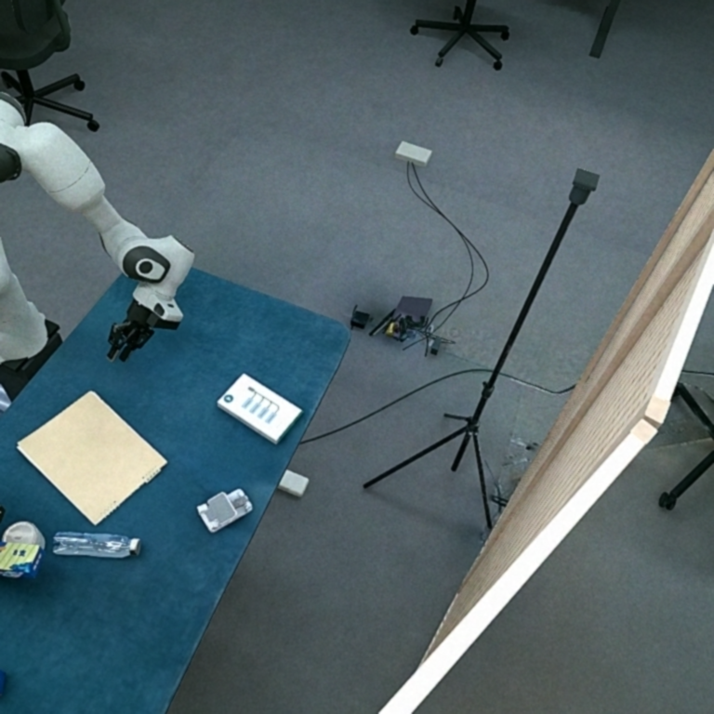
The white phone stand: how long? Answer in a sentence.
My estimate is 0.11m.
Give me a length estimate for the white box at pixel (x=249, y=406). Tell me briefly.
Somewhere around 0.19m.
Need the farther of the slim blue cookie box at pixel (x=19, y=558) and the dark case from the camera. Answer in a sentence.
The dark case lies farther out.
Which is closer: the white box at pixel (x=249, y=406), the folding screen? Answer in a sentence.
The folding screen is closest.
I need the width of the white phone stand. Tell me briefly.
Roughly 0.08m.
